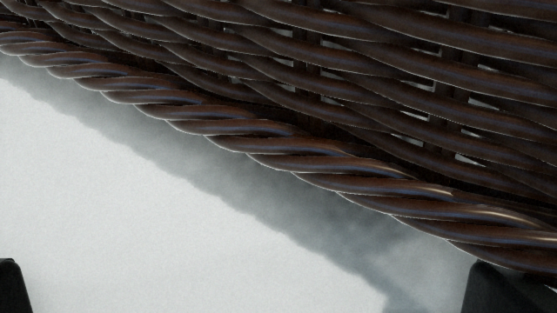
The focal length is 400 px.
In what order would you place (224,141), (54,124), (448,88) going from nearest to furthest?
(448,88), (224,141), (54,124)

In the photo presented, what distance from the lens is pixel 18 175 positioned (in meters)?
0.109

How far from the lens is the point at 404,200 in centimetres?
7.2

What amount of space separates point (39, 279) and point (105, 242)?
0.016 m

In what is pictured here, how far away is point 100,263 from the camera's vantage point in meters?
0.096

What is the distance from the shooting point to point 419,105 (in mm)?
64

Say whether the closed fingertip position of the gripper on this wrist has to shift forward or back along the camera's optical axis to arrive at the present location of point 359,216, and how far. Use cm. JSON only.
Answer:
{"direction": "forward", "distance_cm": 2.4}

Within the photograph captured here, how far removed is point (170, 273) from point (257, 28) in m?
0.060

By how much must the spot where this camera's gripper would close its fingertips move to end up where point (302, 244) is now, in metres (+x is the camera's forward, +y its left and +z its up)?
(0.019, -0.013, 0.006)

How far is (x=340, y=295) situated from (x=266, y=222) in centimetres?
2.5

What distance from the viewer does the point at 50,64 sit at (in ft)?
0.346

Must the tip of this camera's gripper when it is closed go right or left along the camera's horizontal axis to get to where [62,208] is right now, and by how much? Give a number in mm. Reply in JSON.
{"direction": "left", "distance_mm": 50}

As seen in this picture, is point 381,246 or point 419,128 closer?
point 419,128

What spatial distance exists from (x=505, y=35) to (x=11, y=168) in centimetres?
12.0

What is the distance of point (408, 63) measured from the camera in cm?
6.1

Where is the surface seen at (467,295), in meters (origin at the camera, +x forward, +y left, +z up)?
(0.077, -0.037, -0.027)

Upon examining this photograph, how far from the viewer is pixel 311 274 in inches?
3.74

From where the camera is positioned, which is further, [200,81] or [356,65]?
[200,81]

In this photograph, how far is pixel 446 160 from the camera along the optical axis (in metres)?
0.068

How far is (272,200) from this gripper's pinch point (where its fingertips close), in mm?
31

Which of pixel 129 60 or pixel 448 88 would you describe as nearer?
pixel 448 88

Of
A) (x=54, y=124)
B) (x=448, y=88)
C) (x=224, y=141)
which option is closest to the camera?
(x=448, y=88)

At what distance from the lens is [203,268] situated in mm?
96

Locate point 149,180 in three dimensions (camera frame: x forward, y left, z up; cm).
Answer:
(10.8, 3.5, -0.7)

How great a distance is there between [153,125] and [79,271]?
0.147ft

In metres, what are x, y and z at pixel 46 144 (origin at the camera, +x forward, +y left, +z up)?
(0.115, 0.067, 0.003)

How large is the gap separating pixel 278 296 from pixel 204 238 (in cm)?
2.3
